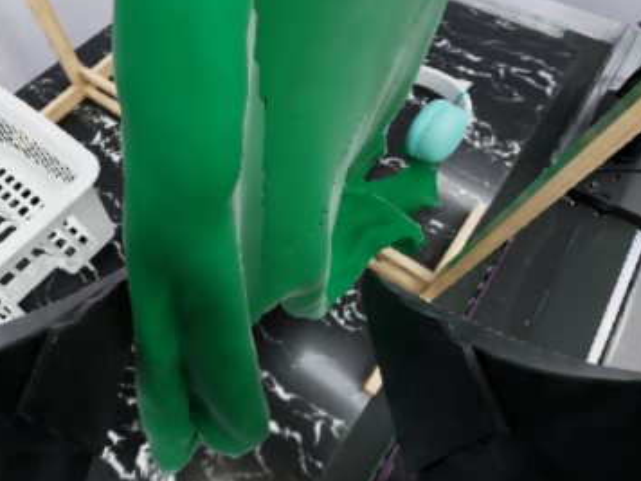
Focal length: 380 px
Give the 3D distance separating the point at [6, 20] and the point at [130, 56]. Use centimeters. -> 70.3
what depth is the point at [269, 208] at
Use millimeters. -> 148
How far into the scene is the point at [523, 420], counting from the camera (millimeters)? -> 77
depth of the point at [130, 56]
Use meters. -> 0.060
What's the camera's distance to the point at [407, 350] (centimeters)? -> 11.7
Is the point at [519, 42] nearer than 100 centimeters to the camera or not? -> Yes
